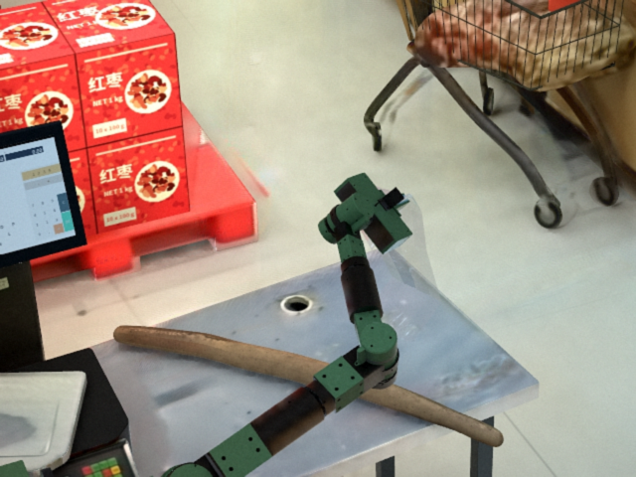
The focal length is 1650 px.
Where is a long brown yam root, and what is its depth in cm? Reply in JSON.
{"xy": [157, 338], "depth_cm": 348.2}
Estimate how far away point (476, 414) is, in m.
3.33
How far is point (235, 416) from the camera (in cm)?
332.3
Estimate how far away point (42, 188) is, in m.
3.11
